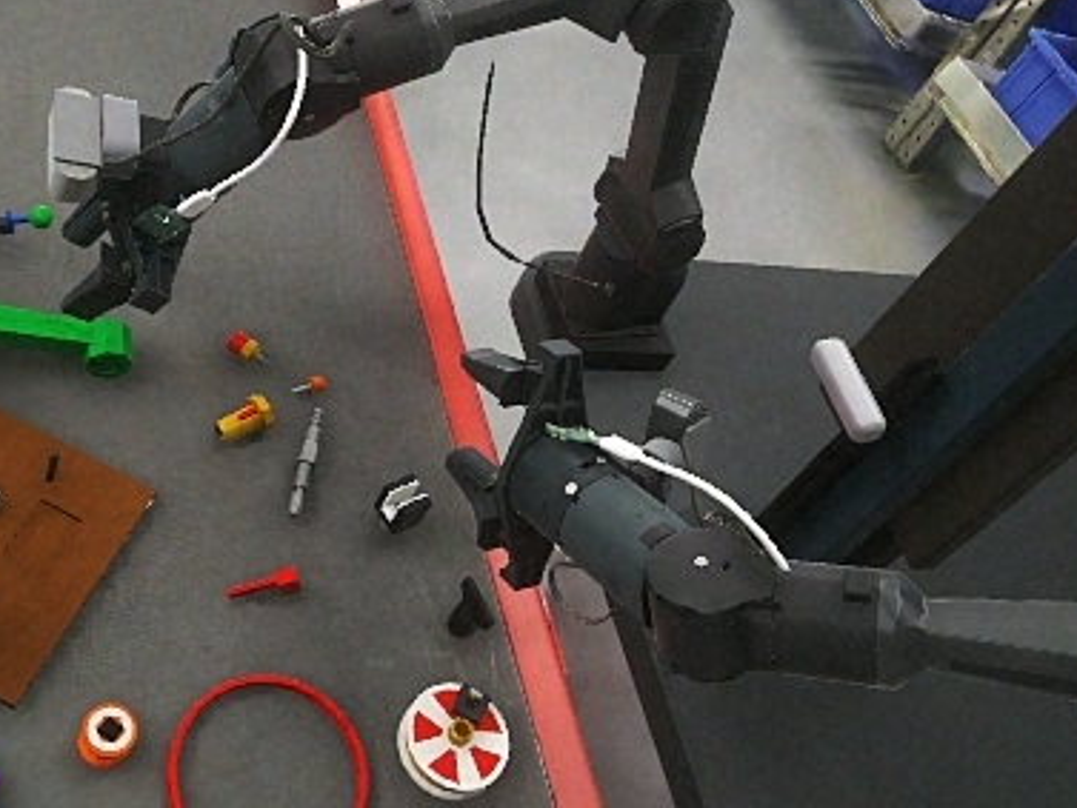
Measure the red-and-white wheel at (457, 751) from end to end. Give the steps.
Physical size ≈ 7.2 cm
Edges: (427, 691), (479, 793)
Apparent size = √((479 - 427)² + (793 - 691)²) = 114 px
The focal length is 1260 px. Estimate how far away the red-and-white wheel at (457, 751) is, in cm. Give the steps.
Depth = focal length × physical size / apparent size = 1260 × 7.2 / 114 = 79.6 cm
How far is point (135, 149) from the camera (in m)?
0.788
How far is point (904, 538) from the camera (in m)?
0.959
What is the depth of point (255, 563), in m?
0.887
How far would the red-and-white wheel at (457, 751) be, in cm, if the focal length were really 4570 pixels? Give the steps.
Depth = focal length × physical size / apparent size = 4570 × 7.2 / 114 = 288.6 cm
